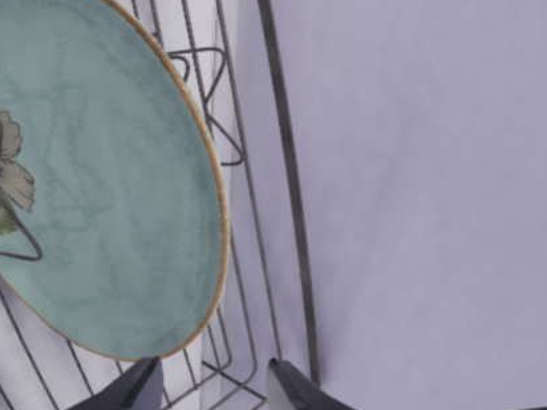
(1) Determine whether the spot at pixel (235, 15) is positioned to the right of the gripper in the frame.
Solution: yes
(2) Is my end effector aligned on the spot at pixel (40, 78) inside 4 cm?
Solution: no
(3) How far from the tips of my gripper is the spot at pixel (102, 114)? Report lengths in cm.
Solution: approximately 11.6 cm
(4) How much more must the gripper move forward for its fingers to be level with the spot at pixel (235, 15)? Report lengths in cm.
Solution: approximately 36.9 cm
